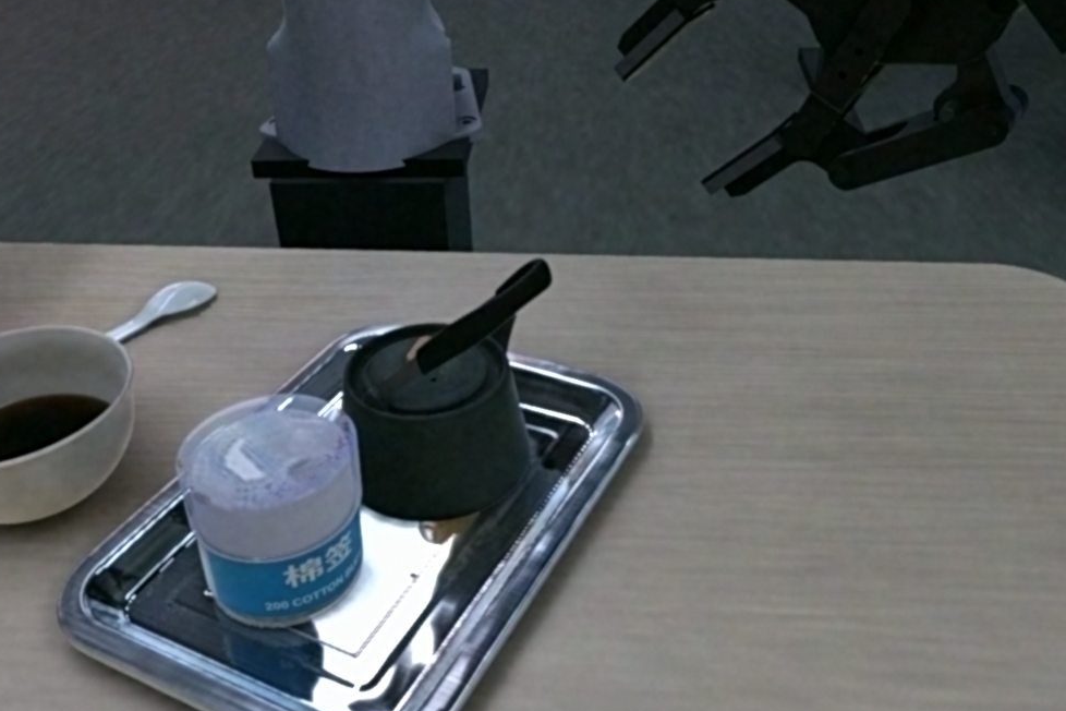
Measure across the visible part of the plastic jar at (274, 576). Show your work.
Physical size ≈ 6.7 cm
Edges: (210, 590), (362, 557)
Apparent size = √((362 − 210)² + (590 − 557)²) = 156 px
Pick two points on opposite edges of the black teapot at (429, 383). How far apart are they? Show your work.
Physical size ≈ 8.4 cm
Edges: (343, 373), (517, 395)
Apparent size = √((517 − 343)² + (395 − 373)²) = 175 px
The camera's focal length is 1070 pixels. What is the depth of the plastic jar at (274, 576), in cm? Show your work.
Depth = focal length × physical size ÷ apparent size = 1070 × 6.7 ÷ 156 = 46.0 cm
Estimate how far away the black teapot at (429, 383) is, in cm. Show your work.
Depth = focal length × physical size ÷ apparent size = 1070 × 8.4 ÷ 175 = 51.4 cm
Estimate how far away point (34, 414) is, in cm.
57.0
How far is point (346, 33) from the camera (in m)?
0.789
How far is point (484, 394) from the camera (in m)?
0.505
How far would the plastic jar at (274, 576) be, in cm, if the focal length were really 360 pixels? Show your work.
Depth = focal length × physical size ÷ apparent size = 360 × 6.7 ÷ 156 = 15.5 cm
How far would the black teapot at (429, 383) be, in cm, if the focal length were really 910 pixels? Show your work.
Depth = focal length × physical size ÷ apparent size = 910 × 8.4 ÷ 175 = 43.7 cm
